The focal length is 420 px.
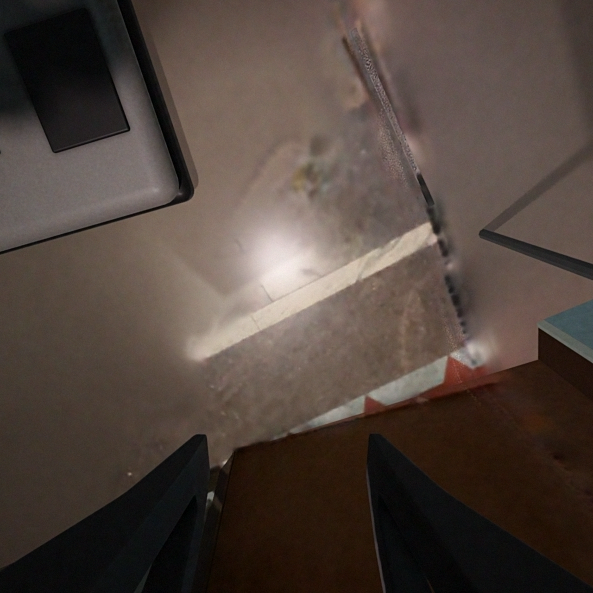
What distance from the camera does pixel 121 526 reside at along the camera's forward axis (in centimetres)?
6.5

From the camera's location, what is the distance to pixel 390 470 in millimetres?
86

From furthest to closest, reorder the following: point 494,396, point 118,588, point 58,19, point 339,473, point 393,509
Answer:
point 494,396, point 339,473, point 58,19, point 393,509, point 118,588

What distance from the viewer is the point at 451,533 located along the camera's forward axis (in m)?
0.062

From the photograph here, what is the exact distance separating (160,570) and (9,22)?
0.929 meters

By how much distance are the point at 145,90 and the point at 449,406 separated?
0.972 m

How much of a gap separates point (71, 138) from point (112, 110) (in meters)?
0.093

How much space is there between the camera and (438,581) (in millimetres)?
62

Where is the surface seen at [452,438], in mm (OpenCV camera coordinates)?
(352, 320, 953)

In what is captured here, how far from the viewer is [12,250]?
3.038ft

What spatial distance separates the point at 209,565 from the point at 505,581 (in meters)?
0.971

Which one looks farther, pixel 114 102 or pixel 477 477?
pixel 477 477

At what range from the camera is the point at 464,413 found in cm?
102.0

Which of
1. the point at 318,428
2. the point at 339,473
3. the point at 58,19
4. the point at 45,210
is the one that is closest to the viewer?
the point at 58,19

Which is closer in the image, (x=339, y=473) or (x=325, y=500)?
(x=325, y=500)

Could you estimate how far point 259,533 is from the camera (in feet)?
2.910

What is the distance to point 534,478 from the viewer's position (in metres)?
0.786

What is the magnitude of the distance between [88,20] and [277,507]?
1004mm

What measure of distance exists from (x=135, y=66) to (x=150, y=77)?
67 mm

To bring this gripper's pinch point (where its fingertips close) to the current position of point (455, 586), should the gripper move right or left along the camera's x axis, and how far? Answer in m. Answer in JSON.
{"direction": "right", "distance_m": 0.023}

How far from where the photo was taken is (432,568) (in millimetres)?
64

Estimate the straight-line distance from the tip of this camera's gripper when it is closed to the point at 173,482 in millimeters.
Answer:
38

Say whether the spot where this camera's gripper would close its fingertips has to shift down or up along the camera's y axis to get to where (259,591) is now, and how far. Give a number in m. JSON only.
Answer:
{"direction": "down", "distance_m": 0.490}

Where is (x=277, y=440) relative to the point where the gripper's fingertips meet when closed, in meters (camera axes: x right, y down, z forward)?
(-0.050, 0.358, 1.064)

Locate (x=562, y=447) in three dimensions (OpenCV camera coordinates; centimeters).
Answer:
(52.1, 29.6, 83.1)

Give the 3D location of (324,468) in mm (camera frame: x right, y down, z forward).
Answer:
(65, 408, 1006)

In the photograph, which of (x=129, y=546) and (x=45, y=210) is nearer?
(x=129, y=546)
